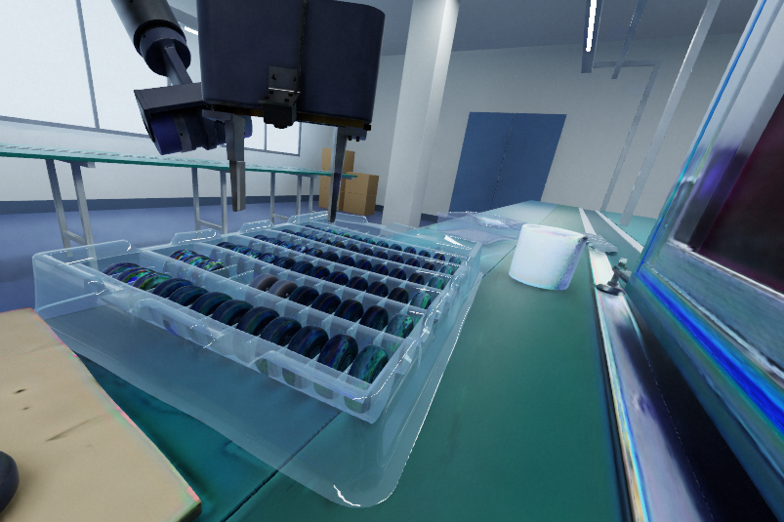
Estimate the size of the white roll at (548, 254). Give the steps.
Physical size ≈ 11.0 cm
Edge pixels: (539, 287), (556, 227)
Size in the image = sqrt((556 - 539)^2 + (287 - 227)^2) = 62 px
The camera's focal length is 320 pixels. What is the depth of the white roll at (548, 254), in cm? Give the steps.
Distance from the camera = focal length * physical size / size in the image = 320 * 11.0 / 62 = 56.8 cm
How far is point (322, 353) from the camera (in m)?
0.205
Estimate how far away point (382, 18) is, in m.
0.271
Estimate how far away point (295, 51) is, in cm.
27.2
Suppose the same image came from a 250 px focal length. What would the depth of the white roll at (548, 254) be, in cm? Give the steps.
Distance from the camera = focal length * physical size / size in the image = 250 * 11.0 / 62 = 44.4 cm
